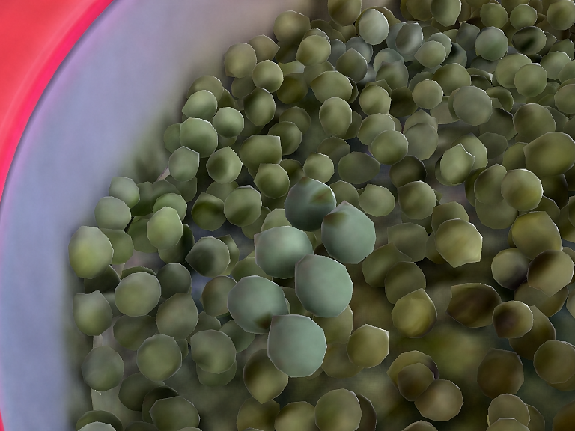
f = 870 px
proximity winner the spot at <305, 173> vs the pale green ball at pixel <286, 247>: pale green ball at pixel <286, 247>
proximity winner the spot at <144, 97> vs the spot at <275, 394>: spot at <275, 394>
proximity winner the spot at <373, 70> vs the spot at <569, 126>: spot at <569, 126>
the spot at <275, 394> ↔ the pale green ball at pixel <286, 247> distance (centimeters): 4
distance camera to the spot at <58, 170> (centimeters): 24
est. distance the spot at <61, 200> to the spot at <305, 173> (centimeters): 7
